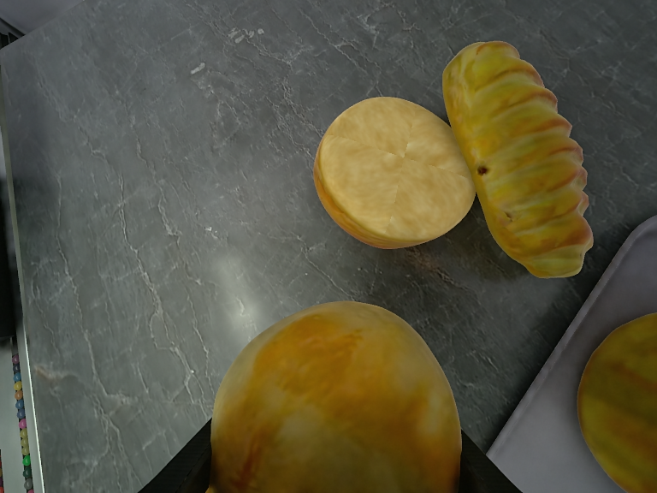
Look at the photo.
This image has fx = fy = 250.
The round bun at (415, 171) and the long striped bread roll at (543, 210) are 2.5 in apart.
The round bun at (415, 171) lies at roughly 5.3 in from the camera.
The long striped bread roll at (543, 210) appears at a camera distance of 4.6 in.
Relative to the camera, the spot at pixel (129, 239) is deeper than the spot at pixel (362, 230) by 3.4 in.
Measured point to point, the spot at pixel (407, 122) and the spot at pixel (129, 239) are 9.6 in apart.
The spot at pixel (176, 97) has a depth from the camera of 9.3 in.
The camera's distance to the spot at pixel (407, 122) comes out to 5.7 in.
